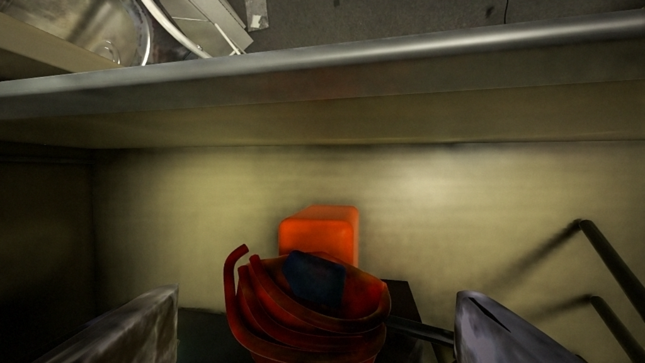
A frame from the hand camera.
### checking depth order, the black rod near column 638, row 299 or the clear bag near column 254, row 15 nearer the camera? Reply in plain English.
The black rod is the nearer one.

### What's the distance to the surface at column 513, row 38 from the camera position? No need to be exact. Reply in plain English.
Its depth is about 2 cm.

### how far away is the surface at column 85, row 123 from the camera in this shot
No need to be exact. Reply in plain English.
It's about 16 cm away.

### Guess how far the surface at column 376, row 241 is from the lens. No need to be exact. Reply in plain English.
Looks like 26 cm.

